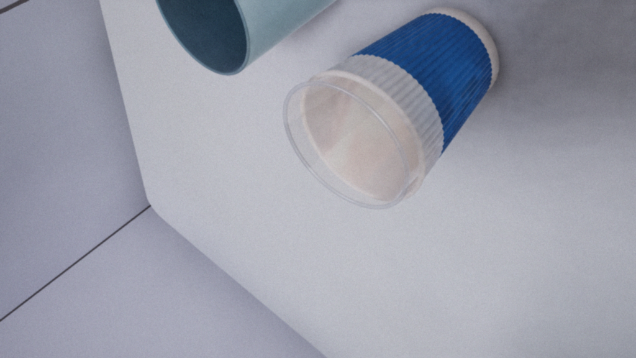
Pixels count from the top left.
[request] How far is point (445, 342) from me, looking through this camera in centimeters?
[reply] 55.1 cm
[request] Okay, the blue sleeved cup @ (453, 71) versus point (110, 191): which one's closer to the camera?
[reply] the blue sleeved cup @ (453, 71)
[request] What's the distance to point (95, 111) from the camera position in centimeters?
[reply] 68.7 cm
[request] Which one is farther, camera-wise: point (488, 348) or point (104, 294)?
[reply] point (104, 294)
